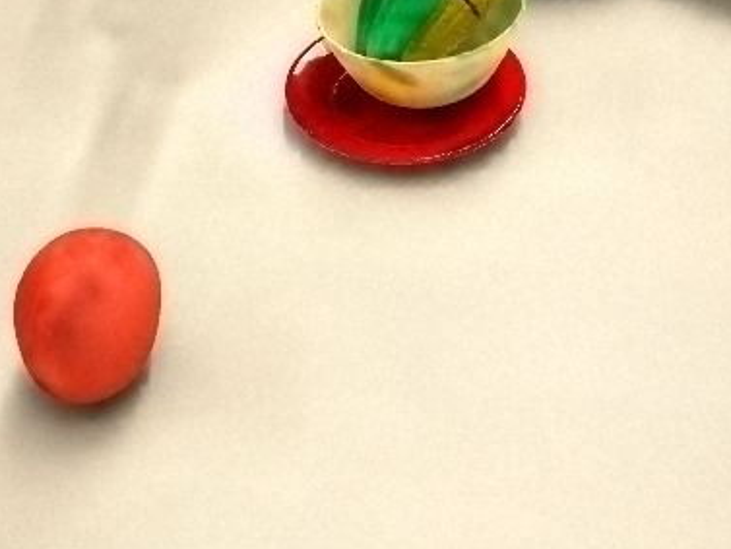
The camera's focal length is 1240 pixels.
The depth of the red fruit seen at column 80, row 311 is 37.3 cm.
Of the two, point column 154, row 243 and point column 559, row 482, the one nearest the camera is point column 559, row 482.
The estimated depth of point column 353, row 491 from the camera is 38.3 cm.
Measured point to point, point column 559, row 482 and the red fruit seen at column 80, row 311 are 15.5 cm apart.
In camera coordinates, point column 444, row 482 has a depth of 38.5 cm.
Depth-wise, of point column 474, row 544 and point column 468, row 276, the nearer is point column 474, row 544.
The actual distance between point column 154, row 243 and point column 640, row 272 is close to 17.7 cm.
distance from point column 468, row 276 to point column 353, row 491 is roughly 9.8 cm
